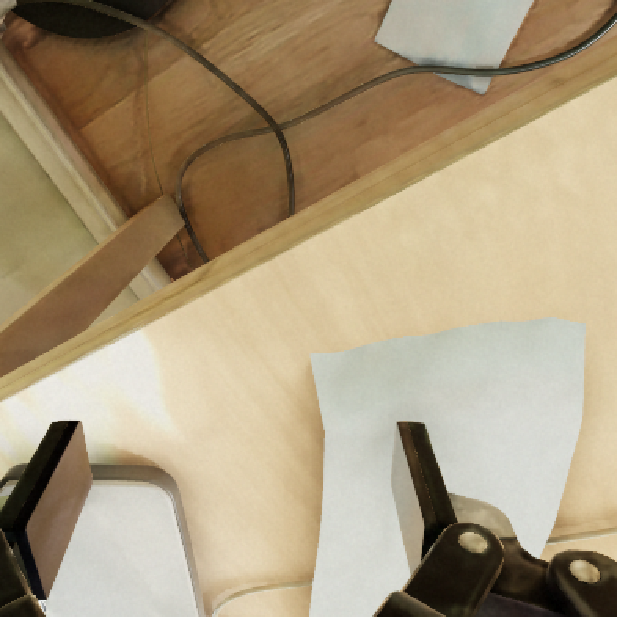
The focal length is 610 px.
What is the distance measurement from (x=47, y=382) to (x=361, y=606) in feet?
0.44

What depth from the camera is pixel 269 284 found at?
17.5 centimetres

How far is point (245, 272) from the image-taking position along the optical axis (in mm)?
174

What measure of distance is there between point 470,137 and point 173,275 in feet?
2.93

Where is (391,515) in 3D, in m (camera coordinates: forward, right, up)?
(0.194, 0.026, -0.066)

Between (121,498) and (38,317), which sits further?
(38,317)

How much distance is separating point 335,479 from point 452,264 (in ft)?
0.25

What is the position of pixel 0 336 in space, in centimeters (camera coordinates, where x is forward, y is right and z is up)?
(53.8, -27.5, -2.5)

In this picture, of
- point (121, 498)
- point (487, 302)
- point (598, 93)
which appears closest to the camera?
point (598, 93)

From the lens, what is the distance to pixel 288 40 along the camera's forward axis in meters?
0.84

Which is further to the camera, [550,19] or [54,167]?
[54,167]

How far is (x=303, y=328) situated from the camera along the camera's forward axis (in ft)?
0.59

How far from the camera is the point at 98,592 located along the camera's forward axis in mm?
227

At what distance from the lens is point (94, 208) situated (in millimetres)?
917

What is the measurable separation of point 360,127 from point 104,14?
1.237 ft

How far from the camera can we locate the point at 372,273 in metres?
0.17

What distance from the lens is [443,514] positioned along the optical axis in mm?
126
